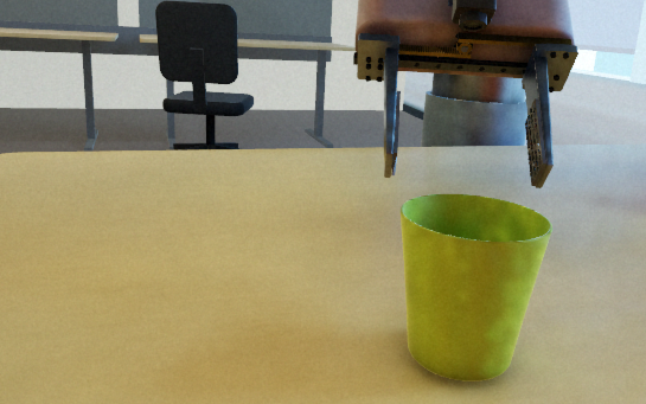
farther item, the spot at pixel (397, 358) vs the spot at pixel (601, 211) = the spot at pixel (601, 211)
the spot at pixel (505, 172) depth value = 72.7 centimetres
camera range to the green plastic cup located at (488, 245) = 25.9 centimetres
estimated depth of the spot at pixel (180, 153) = 74.3 centimetres
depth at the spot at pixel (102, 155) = 71.2 centimetres
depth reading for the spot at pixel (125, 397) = 27.5 centimetres
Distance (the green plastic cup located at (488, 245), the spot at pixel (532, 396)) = 8.5 centimetres
